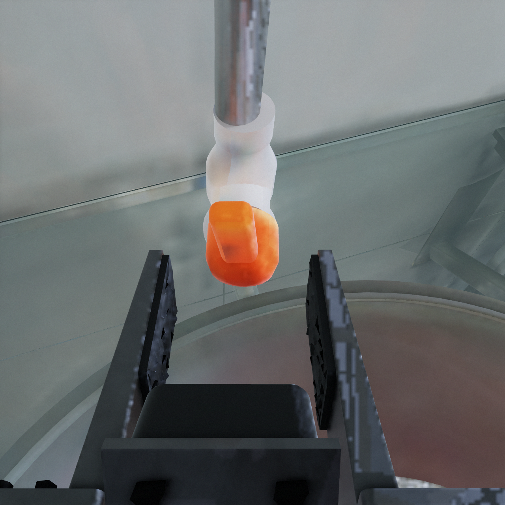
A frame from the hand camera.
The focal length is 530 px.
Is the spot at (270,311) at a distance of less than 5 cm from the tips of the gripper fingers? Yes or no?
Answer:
No
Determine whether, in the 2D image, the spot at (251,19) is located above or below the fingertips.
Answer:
Above
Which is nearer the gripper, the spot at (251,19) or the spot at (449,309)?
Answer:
The spot at (251,19)
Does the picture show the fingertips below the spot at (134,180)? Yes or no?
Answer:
Yes
